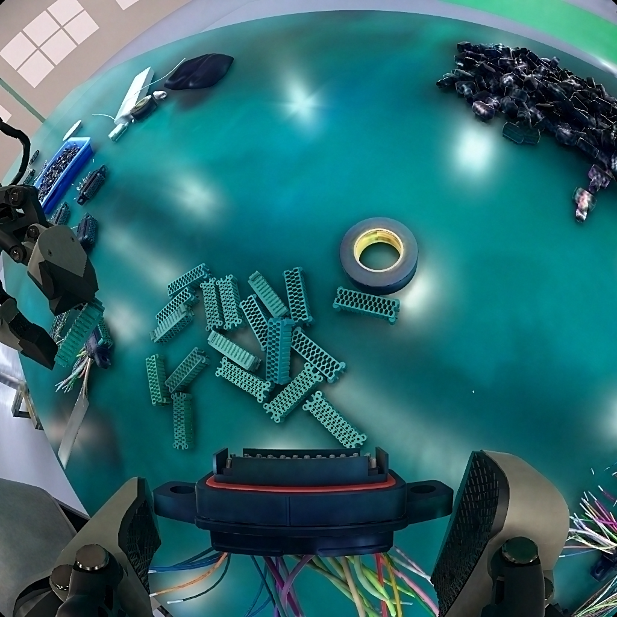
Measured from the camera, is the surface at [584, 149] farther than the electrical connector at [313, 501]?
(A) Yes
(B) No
(A) Yes
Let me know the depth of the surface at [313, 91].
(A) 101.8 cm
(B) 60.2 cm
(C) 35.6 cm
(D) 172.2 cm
(C) 35.6 cm
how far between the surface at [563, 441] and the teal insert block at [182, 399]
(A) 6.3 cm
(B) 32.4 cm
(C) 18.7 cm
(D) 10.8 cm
(B) 32.4 cm
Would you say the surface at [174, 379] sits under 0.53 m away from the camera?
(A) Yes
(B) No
(A) Yes
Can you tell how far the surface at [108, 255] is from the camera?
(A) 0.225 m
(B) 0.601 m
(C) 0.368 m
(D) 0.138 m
(C) 0.368 m
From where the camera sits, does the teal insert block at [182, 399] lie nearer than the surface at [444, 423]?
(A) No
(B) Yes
(A) No
